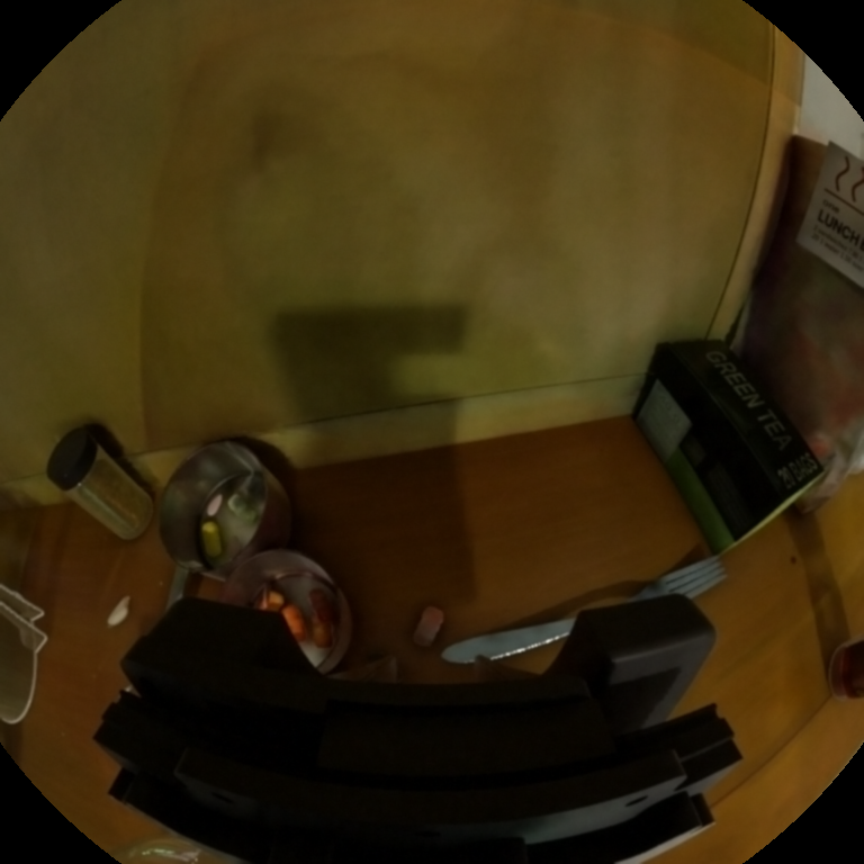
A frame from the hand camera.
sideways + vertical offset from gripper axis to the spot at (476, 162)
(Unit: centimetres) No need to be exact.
Shift it 2 cm right and 21 cm up.
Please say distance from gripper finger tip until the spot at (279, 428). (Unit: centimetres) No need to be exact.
Something like 16 cm.
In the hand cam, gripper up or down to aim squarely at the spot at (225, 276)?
Nudge it up.
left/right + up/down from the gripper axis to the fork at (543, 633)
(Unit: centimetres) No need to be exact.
Move the gripper 6 cm right and 2 cm down.
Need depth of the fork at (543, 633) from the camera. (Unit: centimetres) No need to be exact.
Maybe 17 cm.
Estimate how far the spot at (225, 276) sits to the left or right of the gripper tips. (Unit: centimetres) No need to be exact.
10 cm left, more or less.
